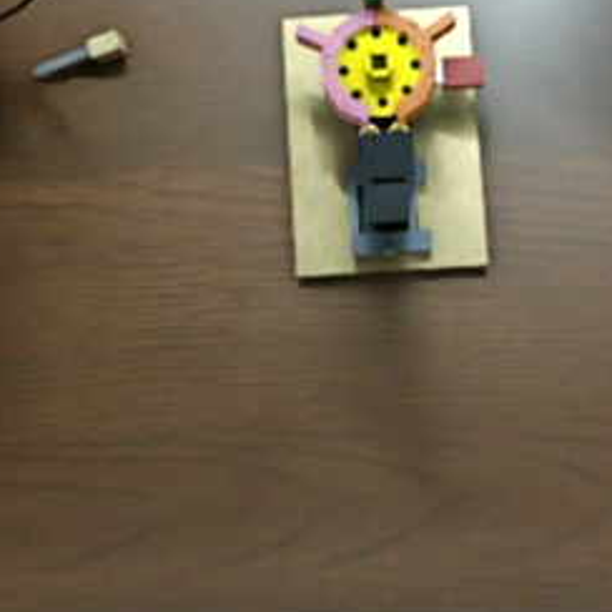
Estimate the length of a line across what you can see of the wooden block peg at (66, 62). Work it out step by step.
Physical span ≈ 7.5 cm
Endpoints: (35, 75), (123, 40)
Span in the image = √((123 - 35)² + (75 - 40)²) = 95 px
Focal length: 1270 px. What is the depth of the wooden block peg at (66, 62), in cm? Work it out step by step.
Distance = focal length × physical span / span in the image = 1270 × 7.5 / 95 = 100.3 cm
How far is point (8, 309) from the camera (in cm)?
94.9
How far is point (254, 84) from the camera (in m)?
0.968
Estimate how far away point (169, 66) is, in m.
0.974
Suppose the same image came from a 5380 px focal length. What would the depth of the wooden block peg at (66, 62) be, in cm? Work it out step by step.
Distance = focal length × physical span / span in the image = 5380 × 7.5 / 95 = 424.7 cm
